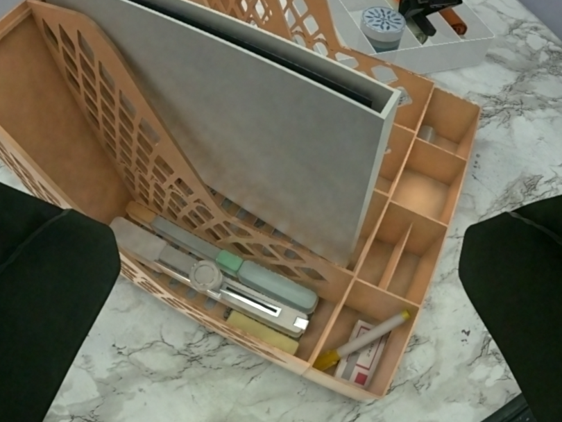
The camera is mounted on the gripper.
What's the camera's distance to the spot at pixel (114, 44), in millimeters? Number only. Answer: 208
Between the spot at pixel (16, 396) and the spot at pixel (186, 137), how much farther out is the latter, in millimeters? Number only. Answer: 249
Compute the depth of the spot at pixel (112, 391) in camera coordinates. Answer in millimeters. Number only. Answer: 355
What's the distance to the spot at pixel (529, 354) from the camera position, in millimeters? Number only. Answer: 63
How far apart, point to point, are the spot at pixel (112, 391) and the spot at pixel (529, 354), in millimeters? Number only. Answer: 394
